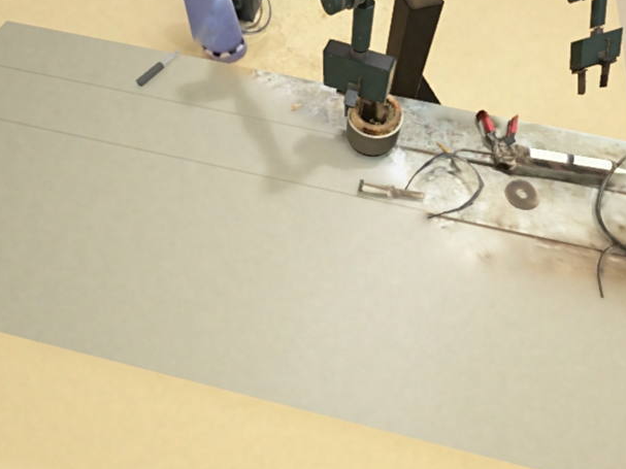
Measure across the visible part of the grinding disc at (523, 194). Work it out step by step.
Actual size: about 9.1 cm
Endpoints: (505, 189), (540, 200)
Apparent size = sqrt((540 - 505)^2 + (200 - 189)^2) = 37 px
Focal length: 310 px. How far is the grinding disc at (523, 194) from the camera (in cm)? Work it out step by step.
Distance from the camera = focal length * actual size / apparent size = 310 * 9.1 / 37 = 76.2 cm
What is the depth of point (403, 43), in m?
1.215
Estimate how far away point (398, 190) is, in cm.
78.4
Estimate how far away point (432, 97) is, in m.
1.684
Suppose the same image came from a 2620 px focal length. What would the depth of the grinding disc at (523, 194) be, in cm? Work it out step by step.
Distance from the camera = focal length * actual size / apparent size = 2620 * 9.1 / 37 = 644.4 cm
